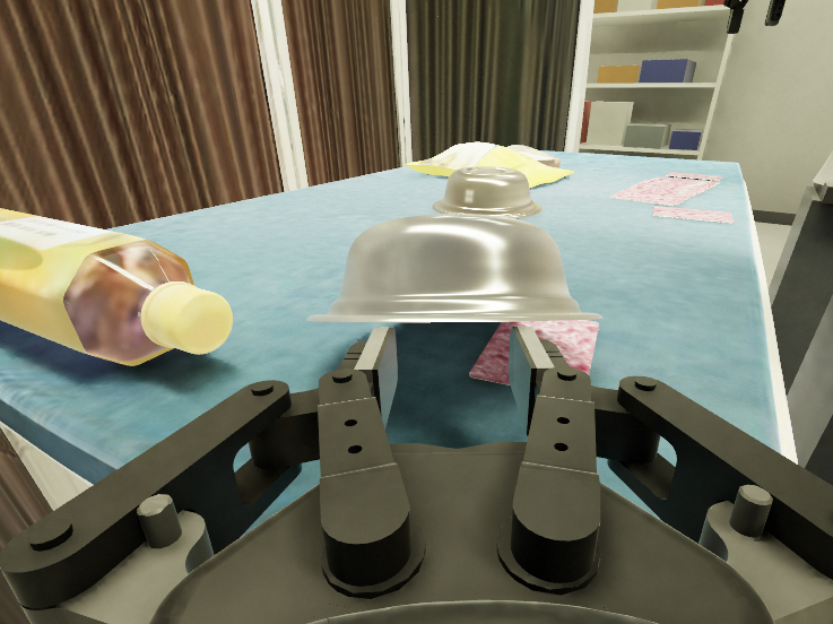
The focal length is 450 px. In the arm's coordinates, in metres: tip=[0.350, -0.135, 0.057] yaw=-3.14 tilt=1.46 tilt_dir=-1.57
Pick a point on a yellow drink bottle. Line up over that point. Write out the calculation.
Yellow drink bottle: pixel (98, 314)
Going straight down, the gripper lands at: (453, 450)
Error right in the image ≈ -0.159 m
Error up in the image ≈ 0.050 m
Image right, in the arm's axes = (cos(yaw), sin(yaw)) = (cos(-3.14), sin(-3.14)) = (-1.000, -0.002)
Image up, in the arm's axes = (-sin(yaw), cos(yaw)) = (0.002, -1.000)
Move = error right × image right + error up × image up = -0.159 × (-1.000, -0.002) + 0.050 × (0.002, -1.000) = (0.159, -0.050) m
New position = tip + move = (0.350, -0.135) + (0.159, -0.050) = (0.509, -0.185) m
Distance to move = √(0.159² + (-0.050)²) = 0.167 m
Lined up to begin with (within 0.02 m)? 0.167 ≥ 0.02, so no
